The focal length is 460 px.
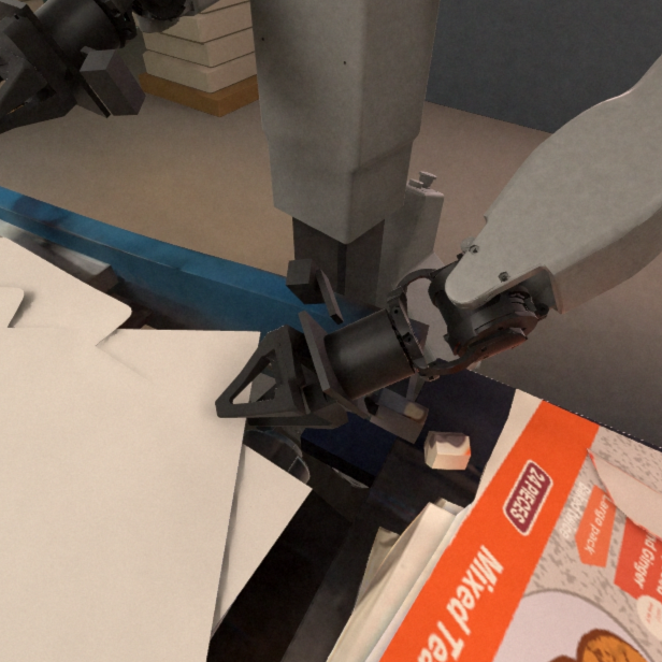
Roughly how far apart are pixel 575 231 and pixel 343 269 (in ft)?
1.657

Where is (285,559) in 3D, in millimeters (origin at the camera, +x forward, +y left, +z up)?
(1059, 106, -526)

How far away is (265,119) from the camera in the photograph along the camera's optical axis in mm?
661

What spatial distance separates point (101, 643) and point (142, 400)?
0.583 feet

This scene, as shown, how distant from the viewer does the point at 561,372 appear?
144.1 centimetres

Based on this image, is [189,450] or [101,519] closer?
[101,519]

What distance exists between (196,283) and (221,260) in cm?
3.8

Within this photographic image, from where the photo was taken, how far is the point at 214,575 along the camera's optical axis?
12.01 inches

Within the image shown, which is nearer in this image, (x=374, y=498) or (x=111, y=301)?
(x=111, y=301)

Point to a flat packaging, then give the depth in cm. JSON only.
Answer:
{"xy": [648, 504], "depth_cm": 43.2}

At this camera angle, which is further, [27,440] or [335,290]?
[335,290]

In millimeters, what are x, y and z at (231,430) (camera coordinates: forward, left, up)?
(380, 82, -82)

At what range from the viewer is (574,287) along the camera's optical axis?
31.9cm

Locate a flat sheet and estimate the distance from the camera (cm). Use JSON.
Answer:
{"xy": [41, 279], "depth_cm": 50.9}

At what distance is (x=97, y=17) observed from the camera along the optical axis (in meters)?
0.395

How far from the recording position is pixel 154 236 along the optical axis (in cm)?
190.4

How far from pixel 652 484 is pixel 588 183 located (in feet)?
1.073

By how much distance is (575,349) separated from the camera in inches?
59.29

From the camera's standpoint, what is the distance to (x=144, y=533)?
32.3 centimetres
